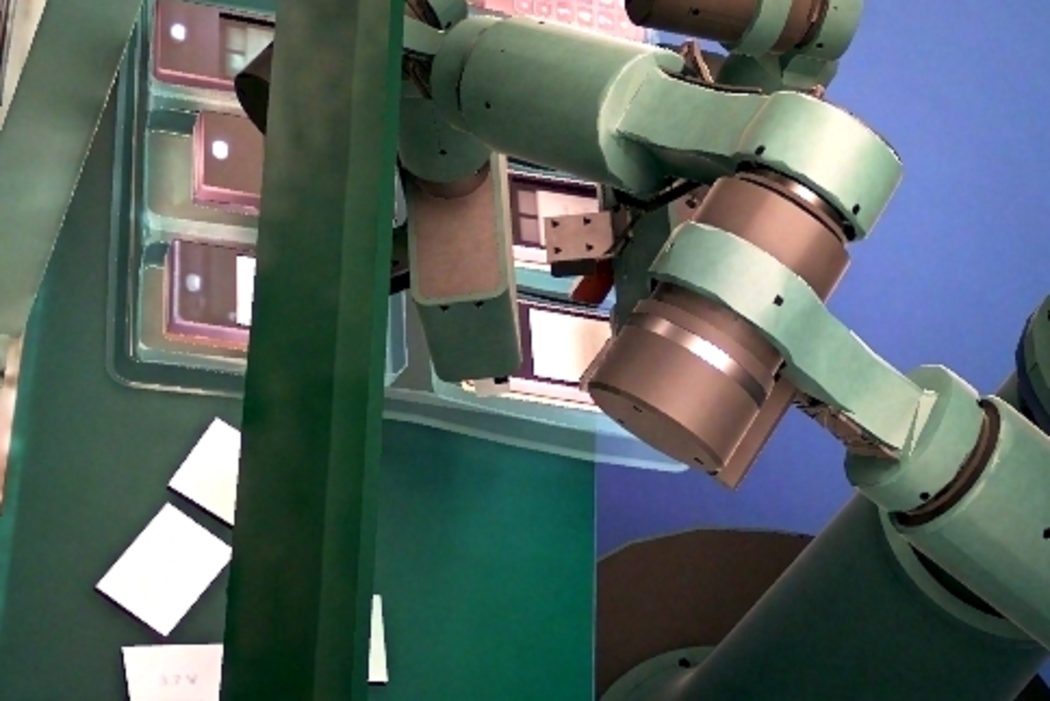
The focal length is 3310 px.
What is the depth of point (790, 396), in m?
1.25
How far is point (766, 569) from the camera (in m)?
2.39
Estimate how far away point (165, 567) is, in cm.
158.6
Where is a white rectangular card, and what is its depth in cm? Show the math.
Location: (176, 556)
Edges: (132, 543), (198, 598)
Apparent size = sqrt((198 - 132)^2 + (598 - 543)^2) = 86 px
Actual size ≈ 4.1 cm
Distance from the camera = focal length * actual size / apparent size = 3310 * 4.1 / 86 = 157.8 cm
